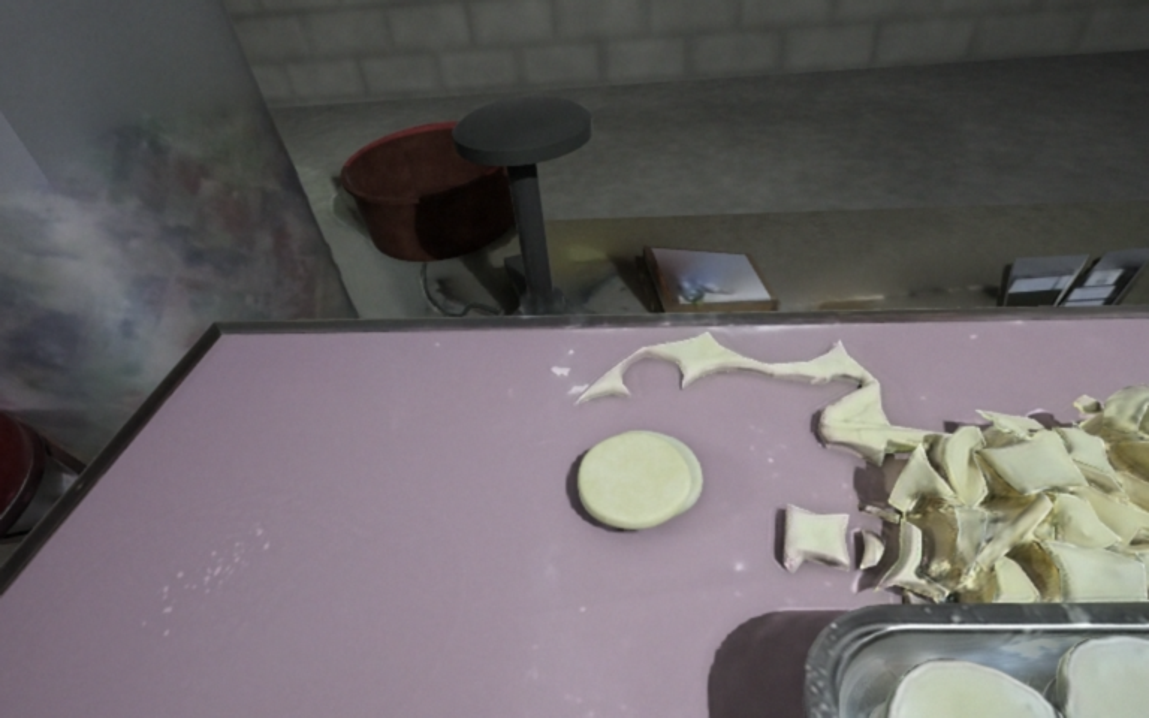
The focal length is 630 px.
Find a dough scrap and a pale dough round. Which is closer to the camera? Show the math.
Dough scrap: at (961, 448), depth ≈ 35.9 cm
Pale dough round: at (645, 474), depth ≈ 40.9 cm
Compare the depths: 35.9 < 40.9
Closer to the camera: dough scrap
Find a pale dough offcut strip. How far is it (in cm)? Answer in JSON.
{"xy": [858, 421], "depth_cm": 43.5}
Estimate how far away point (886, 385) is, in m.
0.478
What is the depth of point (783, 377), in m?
0.491
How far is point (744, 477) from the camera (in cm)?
42.4
